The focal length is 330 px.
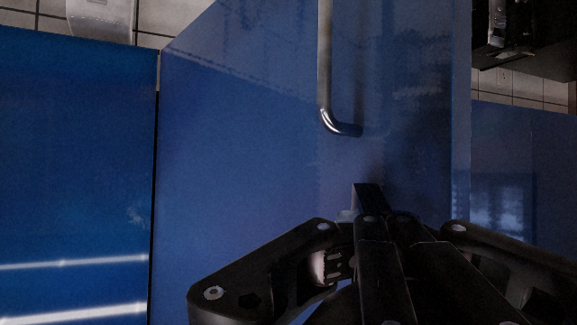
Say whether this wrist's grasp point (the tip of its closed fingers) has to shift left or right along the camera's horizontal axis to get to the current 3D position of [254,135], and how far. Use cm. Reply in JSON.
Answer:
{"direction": "left", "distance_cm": 6.6}

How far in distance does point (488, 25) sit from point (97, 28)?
1.029 metres

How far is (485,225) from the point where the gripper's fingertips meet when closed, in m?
0.715

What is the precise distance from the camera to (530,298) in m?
0.108

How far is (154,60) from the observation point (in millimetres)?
480

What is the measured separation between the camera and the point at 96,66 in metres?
0.451

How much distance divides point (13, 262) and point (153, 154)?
215mm

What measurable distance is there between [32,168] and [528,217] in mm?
1002

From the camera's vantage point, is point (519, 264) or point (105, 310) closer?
point (519, 264)

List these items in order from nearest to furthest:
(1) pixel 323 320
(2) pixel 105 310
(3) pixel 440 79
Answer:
(1) pixel 323 320, (3) pixel 440 79, (2) pixel 105 310

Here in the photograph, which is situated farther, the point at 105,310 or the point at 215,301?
the point at 105,310

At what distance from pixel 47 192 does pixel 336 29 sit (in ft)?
1.408

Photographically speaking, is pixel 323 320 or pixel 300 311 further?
pixel 300 311

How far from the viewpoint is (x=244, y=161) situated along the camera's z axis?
0.279 m

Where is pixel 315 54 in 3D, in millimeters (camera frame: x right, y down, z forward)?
(18, -70, 213)

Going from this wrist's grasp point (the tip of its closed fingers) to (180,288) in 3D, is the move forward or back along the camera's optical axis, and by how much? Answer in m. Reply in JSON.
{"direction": "forward", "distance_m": 0.214}

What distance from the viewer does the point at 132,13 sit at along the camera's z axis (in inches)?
31.39

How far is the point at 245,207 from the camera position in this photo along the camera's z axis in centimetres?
27.5

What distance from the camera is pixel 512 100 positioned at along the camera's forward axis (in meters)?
1.355

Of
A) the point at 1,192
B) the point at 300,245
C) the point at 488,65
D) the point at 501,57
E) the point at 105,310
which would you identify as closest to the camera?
the point at 300,245

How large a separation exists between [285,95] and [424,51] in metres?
0.107

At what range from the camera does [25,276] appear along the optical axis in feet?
1.364

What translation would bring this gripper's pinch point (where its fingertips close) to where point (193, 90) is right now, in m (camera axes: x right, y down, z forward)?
(-0.148, -0.103, 0.208)

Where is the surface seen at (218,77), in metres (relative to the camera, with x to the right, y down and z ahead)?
(-0.070, -0.085, 0.326)

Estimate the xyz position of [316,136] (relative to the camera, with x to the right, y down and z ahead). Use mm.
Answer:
(18, -16, 209)

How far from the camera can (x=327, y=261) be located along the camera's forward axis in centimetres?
11.5

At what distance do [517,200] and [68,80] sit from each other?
3.069 ft
